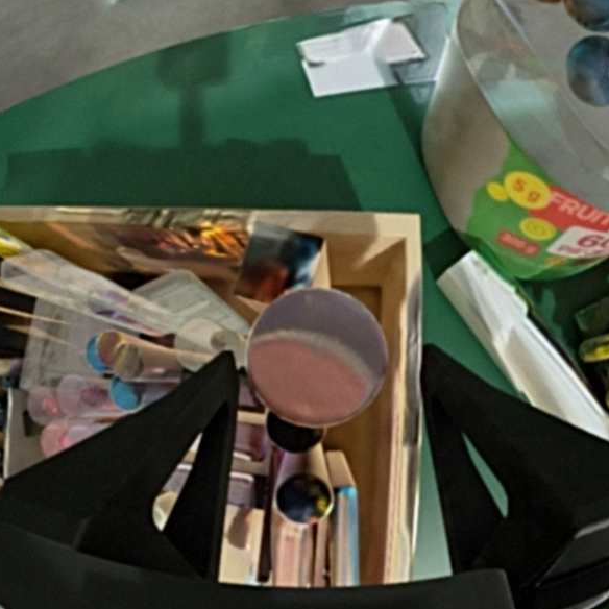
> Which lies at a shorter distance from the camera: the point at (481, 487) or the point at (535, 399)? Use a full sentence.
Checking the point at (481, 487) against the point at (535, 399), the one with less depth is the point at (481, 487).
> depth of the long white slab near (492, 310)
Report lengths in centimeters. Round it. Use a full sentence.
The distance from the camera to the long white slab near (492, 310) comes out to 21 cm.
> How far is the long white slab near (492, 310) to the point at (194, 466), in centimeters? Round it. Use a full sentence.
The actual distance between the long white slab near (492, 310) and the point at (194, 466) is close to 17 cm.
> Please tell me the depth of the point at (438, 414) as seen from the camera. Report lengths in centimeters. Round it. Use a full sentence.
In this image, the depth of the point at (438, 414) is roughly 10 cm.
> How far would I have to move to get from the point at (535, 399) to the point at (195, 561) in a straight line, in centimeters? Round it. Use a full sentence.
The point at (535, 399) and the point at (195, 561) are 20 cm apart.
> Compare the depth of the point at (507, 349) and the point at (194, 466). Which is farther? Use a full sentence.
Between the point at (507, 349) and the point at (194, 466), the greater distance from the camera belongs to the point at (507, 349).
